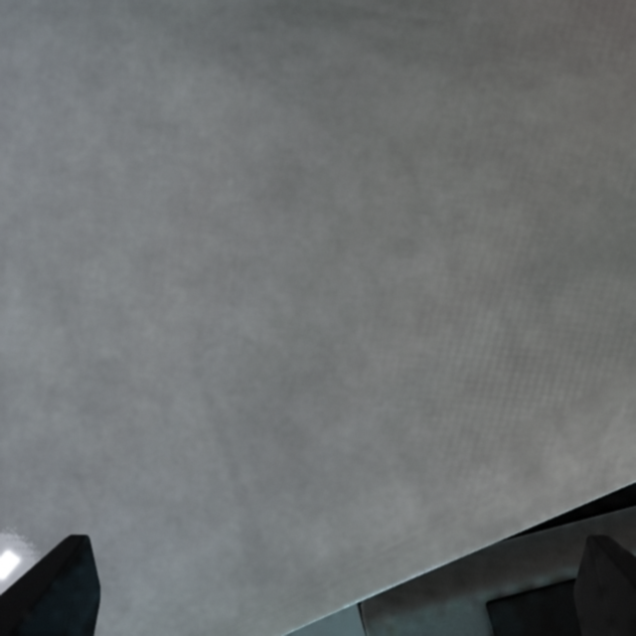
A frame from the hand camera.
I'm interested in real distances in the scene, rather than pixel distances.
Q: distance between the point at column 414, row 620 and the point at column 585, row 559?
A: Close to 750 mm.
Q: distance between the point at column 531, row 544 and the point at column 410, row 626?
A: Close to 167 mm.
Q: distance between the point at column 562, row 606 and the point at column 617, row 583?
A: Close to 777 mm.
Q: Need depth of the point at column 562, row 606 from the camera.
A: Roughly 788 mm from the viewpoint.
Q: Determine whether the point at column 434, row 626 is located at a distance greater than 600 mm from the camera. Yes or no?
A: Yes
Q: Of the point at column 617, row 583 and the point at column 531, row 544, is the latter farther from the camera? Yes or no?
A: Yes
Q: Between the point at column 585, row 559 and the point at column 414, row 620, which is nearer the lens?
A: It's the point at column 585, row 559.
